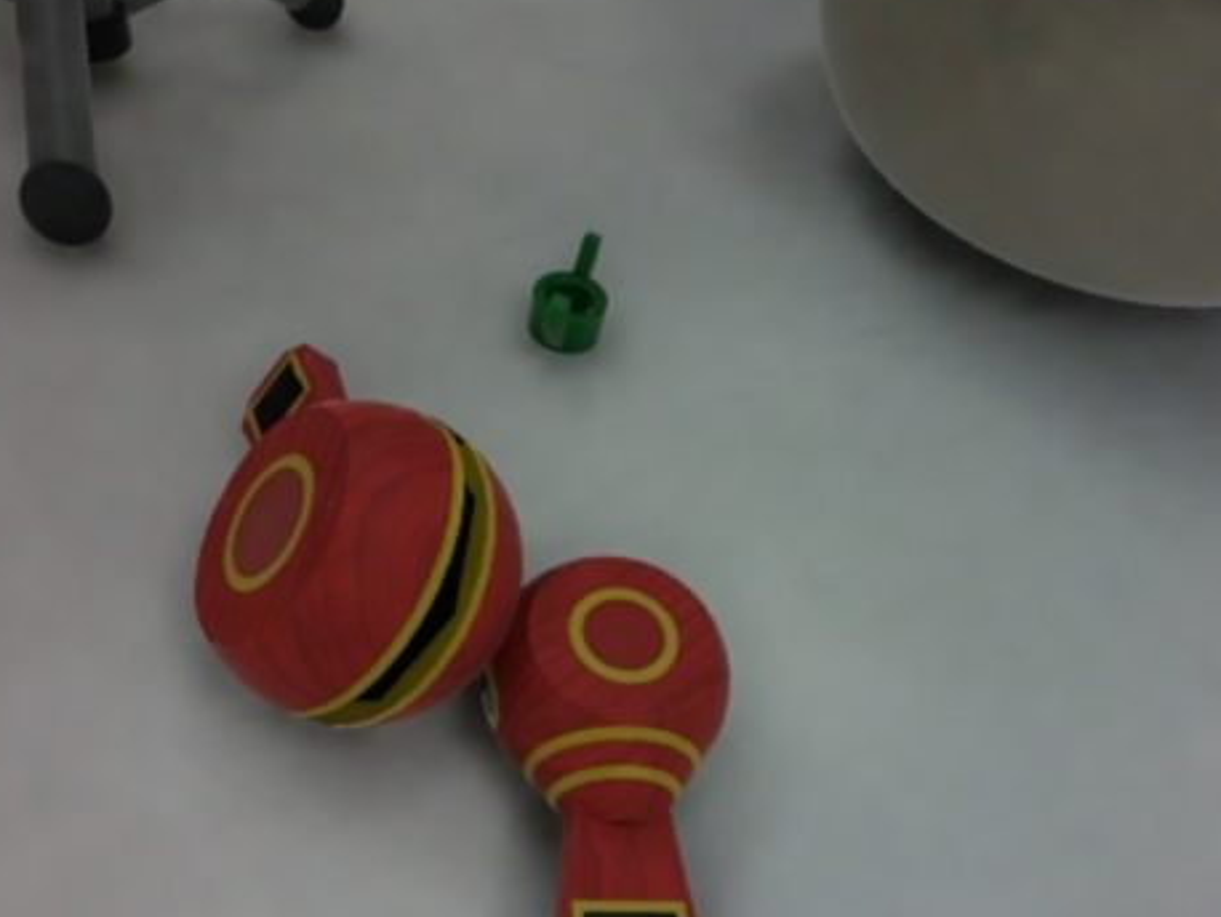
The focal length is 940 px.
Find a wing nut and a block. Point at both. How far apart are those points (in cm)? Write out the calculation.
Wing nut: pixel (558, 313), depth ≈ 20.7 cm
Block: pixel (409, 534), depth ≈ 12.5 cm
Offset in the image plane ≈ 5.4 cm
Depth offset = 20.7 - 12.5 = 8.2 cm
Straight-line distance = √(offset in the image plane² + depth offset²) = √(5.4² + 8.2²) = 9.8 cm
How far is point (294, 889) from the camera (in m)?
0.142
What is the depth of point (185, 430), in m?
0.192
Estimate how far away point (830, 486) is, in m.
0.214
